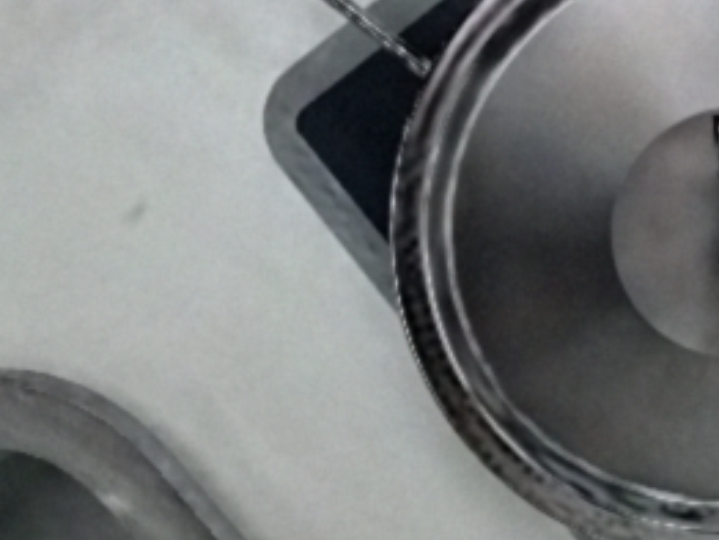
Q: Which is nearer to the camera, would you say: the surface at (338, 245) or the silver lid near (695, 308)? Tell me briefly.
A: Going with the silver lid near (695, 308).
Q: Which is nearer to the camera, would you say: the surface at (130, 119) or the surface at (695, 78)? Tell me briefly.
A: Going with the surface at (695, 78).
Q: Which is nearer to the camera, would you say: the surface at (327, 130) or the surface at (437, 195)? Tell me briefly.
A: Going with the surface at (437, 195).
Q: what is distance of the surface at (37, 280) to the camera
Give it in millimeters. Tell me briefly.
A: Estimated at 156 mm.
Q: Please tell me the depth of the surface at (264, 108) as seen from the camera. Give it in millimeters. Tell me briefly.
A: 140 mm, roughly.
Q: Estimate the distance that separates the surface at (37, 280) and the silver lid near (695, 308). Give it in millimeters. Tell me briefly.
A: Best guess: 117 mm.
Q: Next, the distance between the surface at (264, 108) and the surface at (338, 245). Give it in millimeters. Tell me briefly.
A: approx 28 mm
Q: How far is the surface at (695, 78) to the surface at (437, 195)? Give it in millimeters. Tell me briefly.
A: I get 40 mm.
